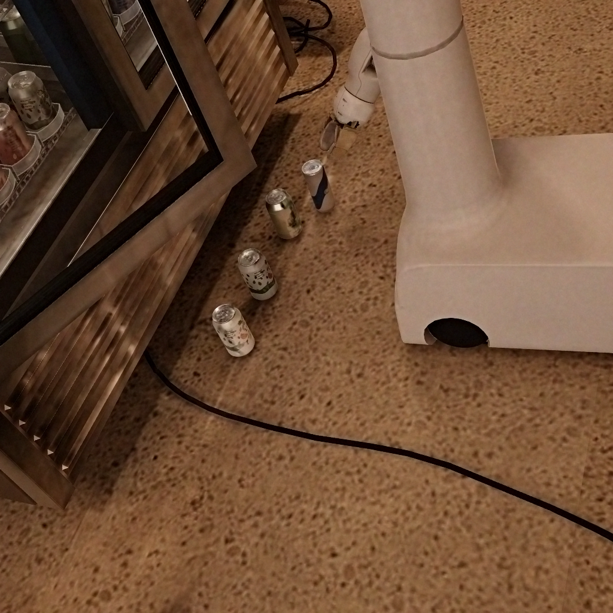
**The slim drink can at 321,198 to the white soda can at 228,313, how far? [m] Answer in JSON.**
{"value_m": 0.44}

**From the camera's point of view, is the slim drink can at 321,198 more than 4.4m away? Answer in JSON.**
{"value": false}

**What's the camera's distance to the white soda can at 228,313? [m] Answer in JSON.**
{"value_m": 1.86}

**The green can at 276,209 from the spot at pixel 568,177, distance? [m] Answer in JSON.**
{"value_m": 0.72}

**Give me the range from the camera to the spot at pixel 604,519. [m] Answer in JSON.**
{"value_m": 1.46}

**Find the distance between the green can at 276,209 and the camera. [m] Answer in JSON.**
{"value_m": 2.05}

